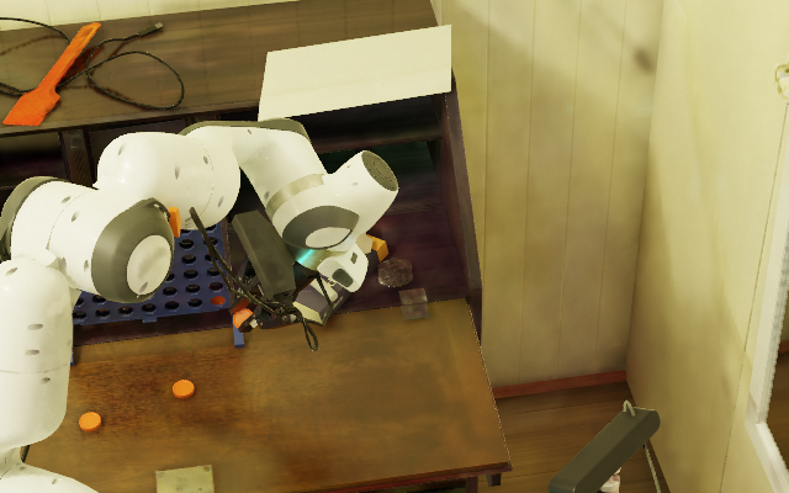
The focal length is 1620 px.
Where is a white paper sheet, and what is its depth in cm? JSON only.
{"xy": [307, 80], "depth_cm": 256.4}
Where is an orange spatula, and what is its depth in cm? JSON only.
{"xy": [36, 111], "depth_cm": 251.0}
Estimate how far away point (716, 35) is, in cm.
263.5
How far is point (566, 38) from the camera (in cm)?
291.3
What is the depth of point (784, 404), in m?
2.483
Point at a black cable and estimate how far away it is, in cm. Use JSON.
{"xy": [147, 32], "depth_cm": 266.5}
